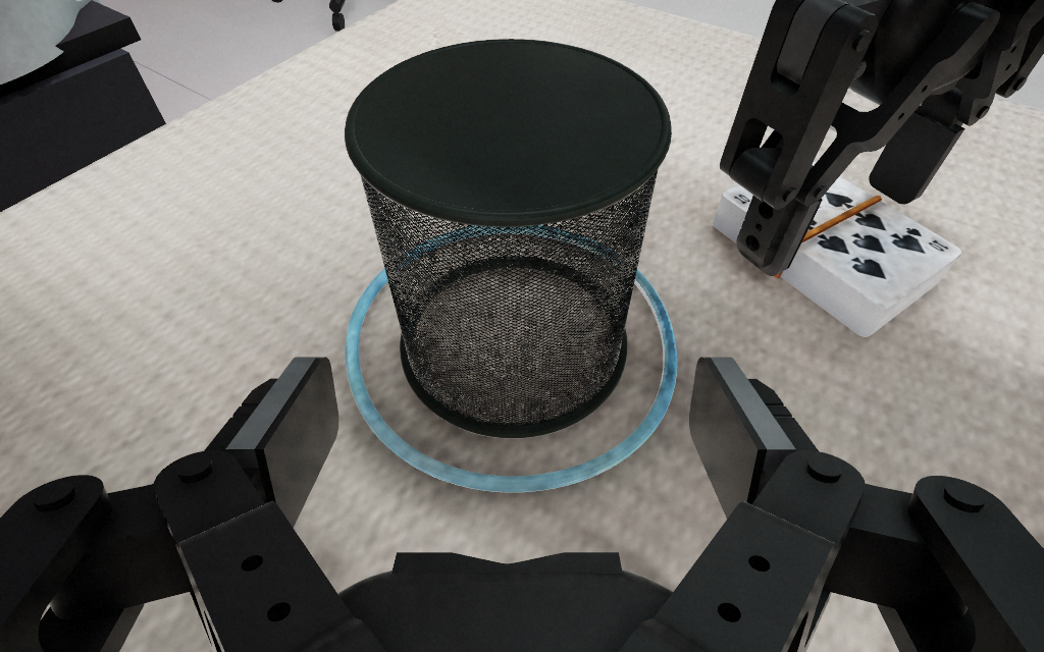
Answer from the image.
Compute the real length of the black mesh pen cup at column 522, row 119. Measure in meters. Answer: 0.126
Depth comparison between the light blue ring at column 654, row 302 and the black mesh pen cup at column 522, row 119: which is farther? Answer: light blue ring
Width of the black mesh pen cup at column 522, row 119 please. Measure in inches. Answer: 2.9
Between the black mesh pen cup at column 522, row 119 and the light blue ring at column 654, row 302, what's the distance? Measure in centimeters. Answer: 11.0
